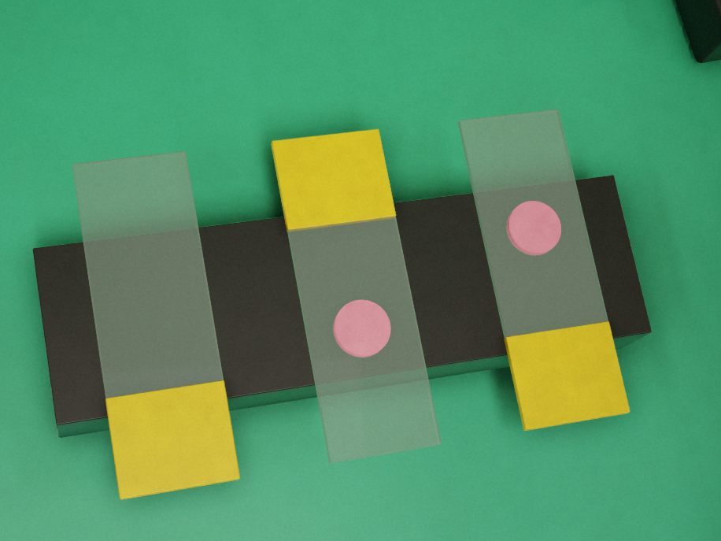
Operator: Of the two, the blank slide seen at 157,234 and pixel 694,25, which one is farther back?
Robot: Pixel 694,25.
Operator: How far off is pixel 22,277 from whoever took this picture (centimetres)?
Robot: Roughly 30.8 cm.
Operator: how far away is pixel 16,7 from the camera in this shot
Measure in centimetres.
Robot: Roughly 32.5 cm.
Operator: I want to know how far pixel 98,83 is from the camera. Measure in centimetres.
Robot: Roughly 32.4 cm.
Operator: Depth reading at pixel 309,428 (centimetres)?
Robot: Roughly 31.2 cm.
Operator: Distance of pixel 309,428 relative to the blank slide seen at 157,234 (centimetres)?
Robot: Roughly 6.0 cm.
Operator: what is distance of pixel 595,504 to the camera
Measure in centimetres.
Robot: Roughly 32.0 cm.
